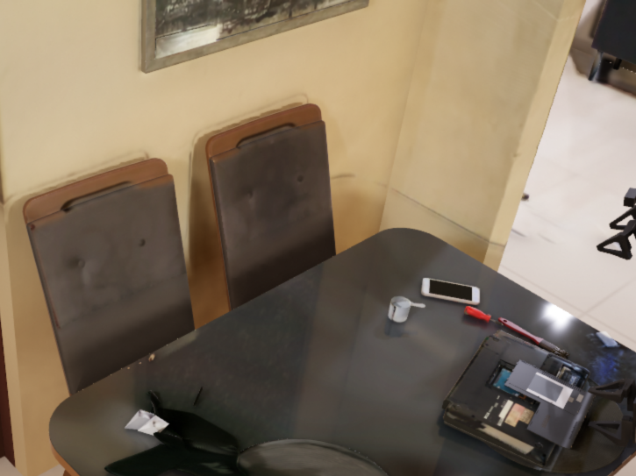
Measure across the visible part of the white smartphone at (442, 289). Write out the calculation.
True size: about 14.6 cm
Opposite edges: (422, 286), (479, 296)
Size in the image = sqrt((479 - 422)^2 + (296 - 286)^2) = 58 px
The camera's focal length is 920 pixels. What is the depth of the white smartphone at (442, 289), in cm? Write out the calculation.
Depth = focal length * true size / size in the image = 920 * 14.6 / 58 = 231.6 cm
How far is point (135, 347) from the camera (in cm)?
245.4
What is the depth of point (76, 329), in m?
2.31
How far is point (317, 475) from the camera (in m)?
1.86
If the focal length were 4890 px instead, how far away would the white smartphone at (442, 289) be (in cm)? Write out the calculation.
Depth = focal length * true size / size in the image = 4890 * 14.6 / 58 = 1230.9 cm
